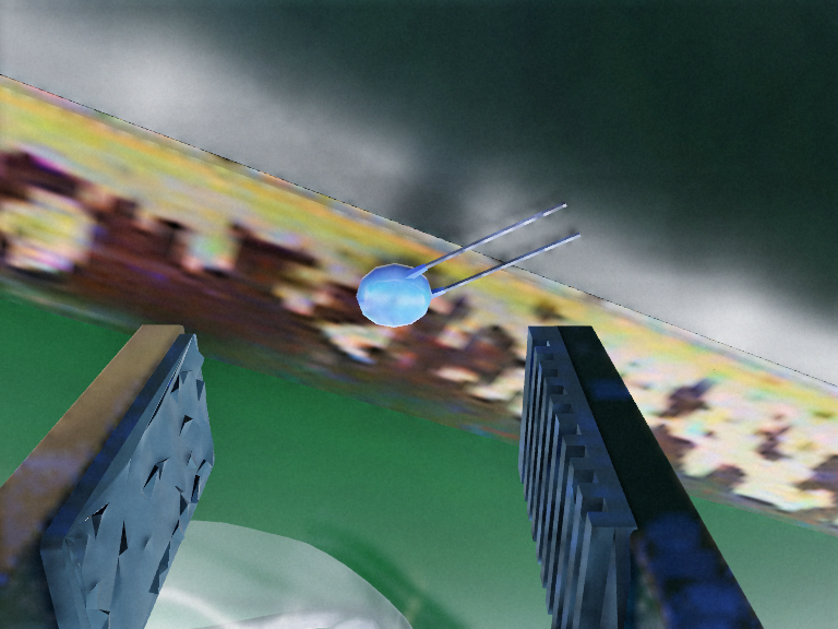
what correction lines the end effector up with the loose blue component at pixel 394,286? horizontal and vertical
I'd say 0.003 m right and 0.009 m up.
How much more forward travel do the fingers need to be level with the loose blue component at pixel 394,286?
0.020 m along the approach axis.
Up or down from the gripper's aim in the wrist cam: how far to point 699,404?
Jog 0.024 m down.
Vertically, in the tool's frame, how far is it from the tool tip's line to point 270,52?
Shift 0.047 m up to line up.
displacement to point 618,149, fingertip origin, gripper axes
You'd move 0.037 m right, 0.033 m up and 0.017 m forward.
How far is point 270,52 in front of your fingers, counting only the direction they point?
Approximately 0.012 m.
From the tips of the fingers, how far forward along the approach axis is point 699,404?
0.036 m in the pointing direction.
